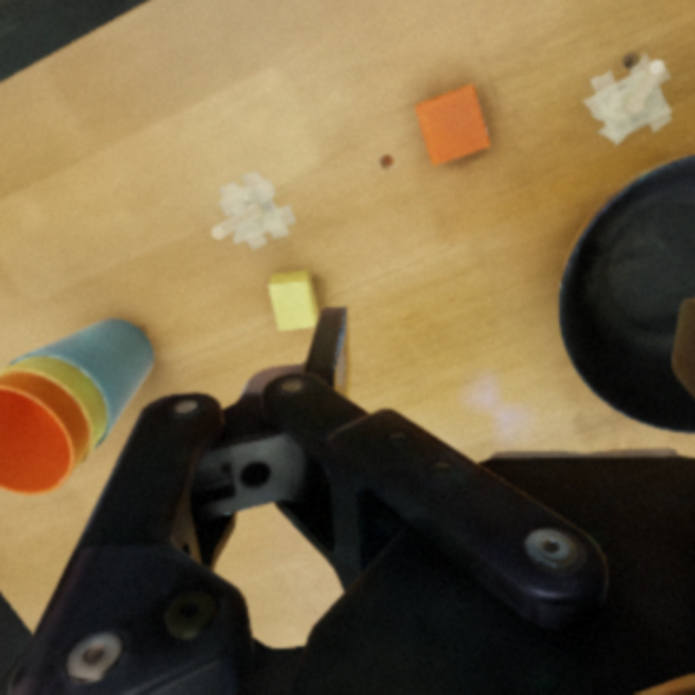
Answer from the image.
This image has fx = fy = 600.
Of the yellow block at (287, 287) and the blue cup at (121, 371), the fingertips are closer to the yellow block.
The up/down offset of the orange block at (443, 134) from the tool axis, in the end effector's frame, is 2.0 centimeters up.
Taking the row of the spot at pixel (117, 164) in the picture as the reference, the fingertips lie below it.
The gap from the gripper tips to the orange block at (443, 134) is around 21.3 centimeters.
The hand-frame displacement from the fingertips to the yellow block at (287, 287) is 10.1 centimeters left, 8.2 centimeters down and 22.2 centimeters forward.
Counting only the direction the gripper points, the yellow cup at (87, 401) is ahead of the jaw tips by 16.3 centimeters.
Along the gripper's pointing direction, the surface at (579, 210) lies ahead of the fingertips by 22.8 centimeters.
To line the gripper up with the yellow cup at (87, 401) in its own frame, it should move 21.8 centimeters left and 13.4 centimeters down.
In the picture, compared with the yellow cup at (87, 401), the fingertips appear higher.
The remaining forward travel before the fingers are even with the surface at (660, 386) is 18.8 centimeters.
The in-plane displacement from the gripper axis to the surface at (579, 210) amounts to 9.2 centimeters right and 3.0 centimeters down.
